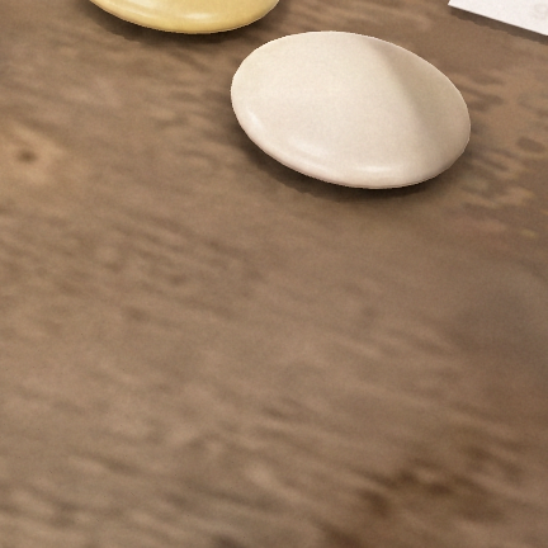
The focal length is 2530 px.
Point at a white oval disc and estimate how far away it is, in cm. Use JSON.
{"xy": [306, 93], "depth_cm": 43.3}
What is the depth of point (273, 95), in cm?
43.4
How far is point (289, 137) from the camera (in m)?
0.428
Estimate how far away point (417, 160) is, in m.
0.427
